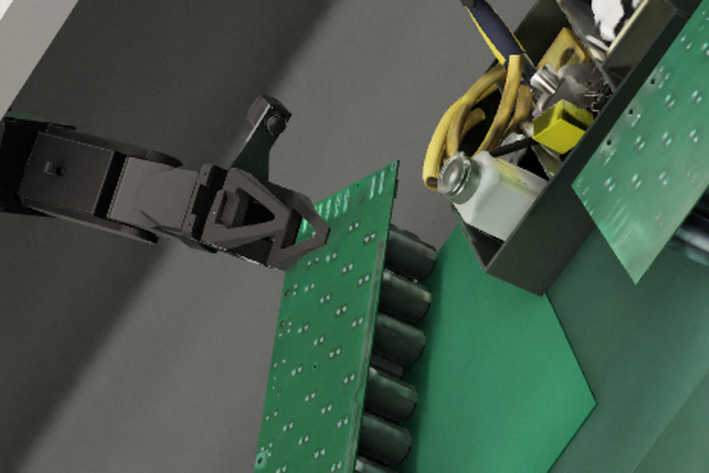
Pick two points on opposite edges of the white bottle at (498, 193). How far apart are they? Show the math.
Actual size ≈ 6.7 cm
Endpoints: (480, 230), (513, 164)
Apparent size = √((513 - 480)² + (230 - 164)²) = 74 px
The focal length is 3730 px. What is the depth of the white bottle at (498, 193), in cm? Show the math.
Distance from the camera = focal length × actual size / apparent size = 3730 × 6.7 / 74 = 337.7 cm
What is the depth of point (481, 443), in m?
3.28
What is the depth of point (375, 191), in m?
3.47
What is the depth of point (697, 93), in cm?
309.1
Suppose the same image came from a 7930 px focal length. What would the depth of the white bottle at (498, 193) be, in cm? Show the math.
Distance from the camera = focal length × actual size / apparent size = 7930 × 6.7 / 74 = 718.0 cm
